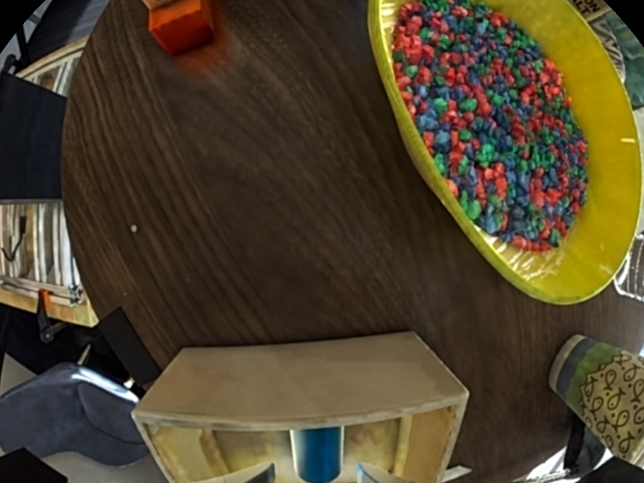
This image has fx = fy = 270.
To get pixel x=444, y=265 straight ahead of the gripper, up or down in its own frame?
Up

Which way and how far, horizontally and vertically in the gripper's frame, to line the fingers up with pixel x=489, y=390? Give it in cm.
12.7cm right, then 1.1cm up

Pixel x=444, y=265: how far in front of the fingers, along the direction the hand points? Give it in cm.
About 2.8cm

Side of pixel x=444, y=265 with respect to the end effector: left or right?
Right

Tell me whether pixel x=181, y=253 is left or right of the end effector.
Left

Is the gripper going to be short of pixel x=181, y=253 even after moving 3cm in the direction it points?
No

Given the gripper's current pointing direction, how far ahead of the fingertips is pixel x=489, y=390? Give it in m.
About 0.061m

